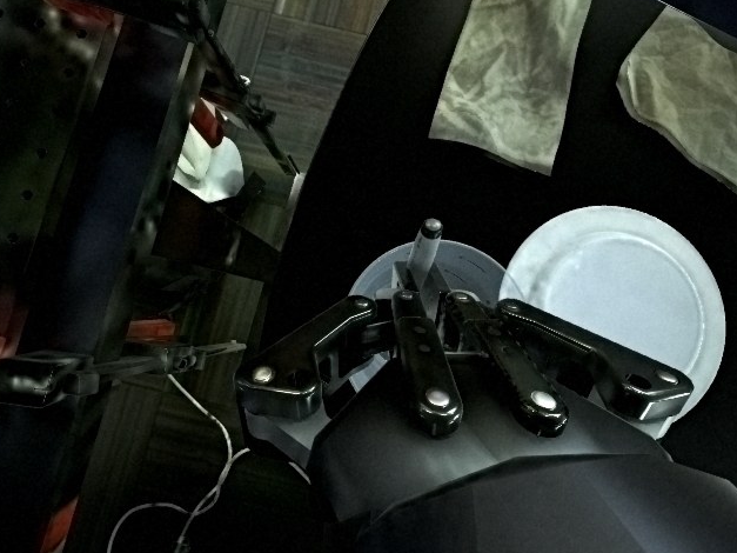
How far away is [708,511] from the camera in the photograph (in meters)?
0.037

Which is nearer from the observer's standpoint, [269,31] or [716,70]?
[716,70]

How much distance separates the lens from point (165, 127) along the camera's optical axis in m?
0.198

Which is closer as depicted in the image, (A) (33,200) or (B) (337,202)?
(A) (33,200)

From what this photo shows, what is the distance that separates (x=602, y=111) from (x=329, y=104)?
2.926 feet

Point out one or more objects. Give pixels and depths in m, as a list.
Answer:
- marker (417, 253): 0.144 m
- beige rectangular sheet (667, 92): 0.284 m

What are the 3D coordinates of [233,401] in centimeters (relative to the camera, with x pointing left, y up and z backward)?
(39.0, -36.3, -92.8)

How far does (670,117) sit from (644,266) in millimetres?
136

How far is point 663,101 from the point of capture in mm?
282

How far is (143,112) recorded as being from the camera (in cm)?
19.9

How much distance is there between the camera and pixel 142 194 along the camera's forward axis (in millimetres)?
194

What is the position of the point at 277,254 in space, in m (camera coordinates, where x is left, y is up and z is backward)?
(0.215, 0.051, -0.766)

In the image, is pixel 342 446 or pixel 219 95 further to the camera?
pixel 219 95

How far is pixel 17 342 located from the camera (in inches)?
7.25

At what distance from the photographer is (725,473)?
260 mm

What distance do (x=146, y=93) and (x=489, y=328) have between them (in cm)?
24.0

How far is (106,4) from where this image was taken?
176mm

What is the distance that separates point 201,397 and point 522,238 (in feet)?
3.195
